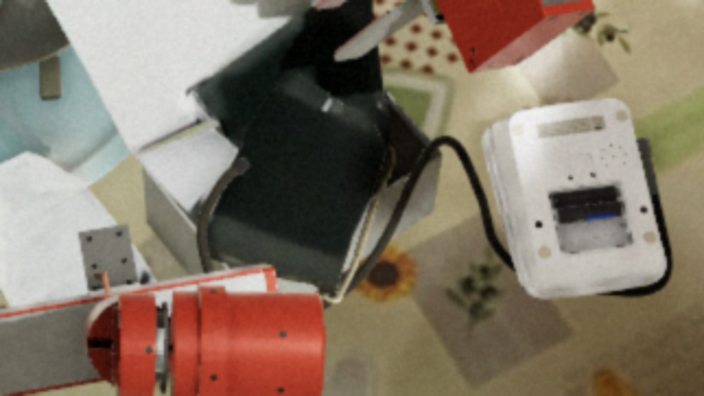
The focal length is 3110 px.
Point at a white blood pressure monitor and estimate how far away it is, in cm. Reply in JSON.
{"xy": [602, 154], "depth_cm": 198.7}
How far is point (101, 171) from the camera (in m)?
2.003
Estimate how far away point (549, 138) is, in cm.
198.6
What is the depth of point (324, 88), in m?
1.968
